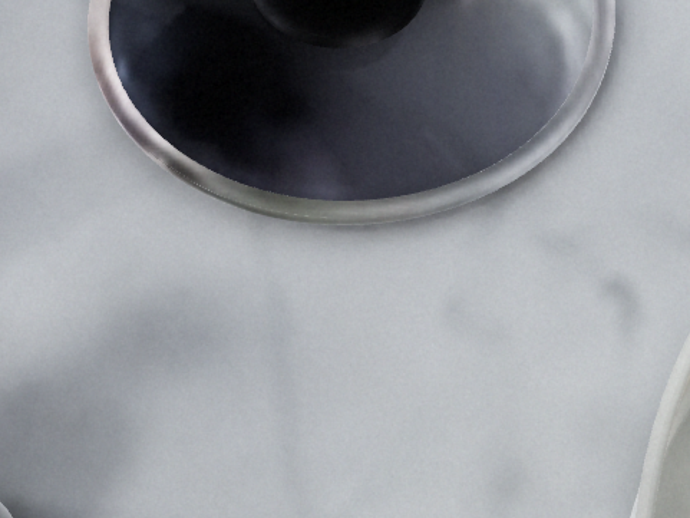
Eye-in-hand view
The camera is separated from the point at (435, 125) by 423mm.
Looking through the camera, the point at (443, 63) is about 432mm away.
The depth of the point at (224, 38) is 443mm.
